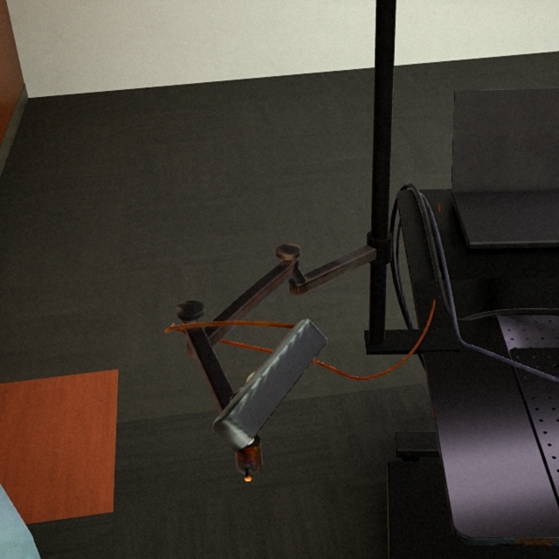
Measured from the camera, pixel (217, 462) sits behind pixel (207, 361) by 1.30 m.
The scene depth at pixel (441, 259) is 1.62 m.
From where the picture was taken, pixel (163, 491) is about 2.17 m away.
Pixel (299, 543) has a depth from the camera of 2.00 m.
